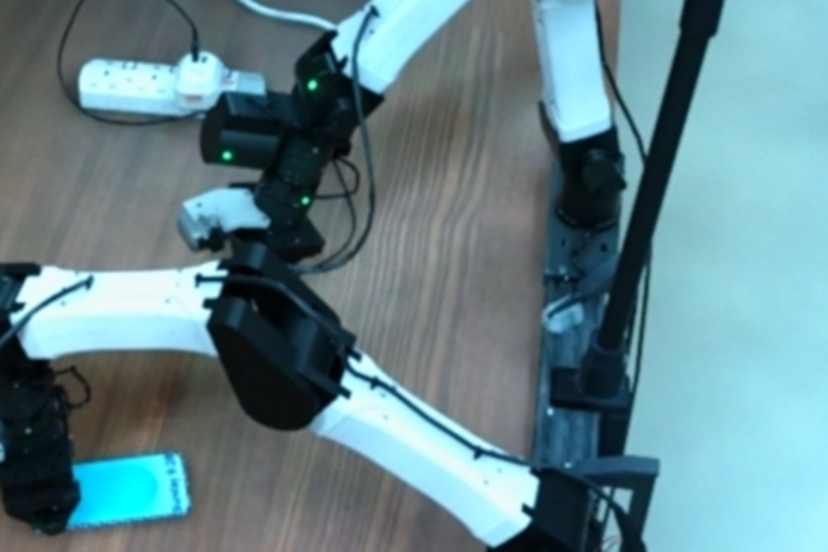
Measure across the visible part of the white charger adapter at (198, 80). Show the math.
True span ~ 5.5 cm
Endpoints: (198, 60), (198, 108)
Span in the image = 108 - 60 = 48 px
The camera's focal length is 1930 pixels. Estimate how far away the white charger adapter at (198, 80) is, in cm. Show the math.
Depth = focal length * true span / span in the image = 1930 * 5.5 / 48 = 221.1 cm
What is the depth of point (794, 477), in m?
2.743
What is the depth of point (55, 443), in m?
1.687
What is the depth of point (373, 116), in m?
2.180
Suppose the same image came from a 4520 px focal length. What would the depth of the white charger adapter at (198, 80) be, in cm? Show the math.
Depth = focal length * true span / span in the image = 4520 * 5.5 / 48 = 517.9 cm
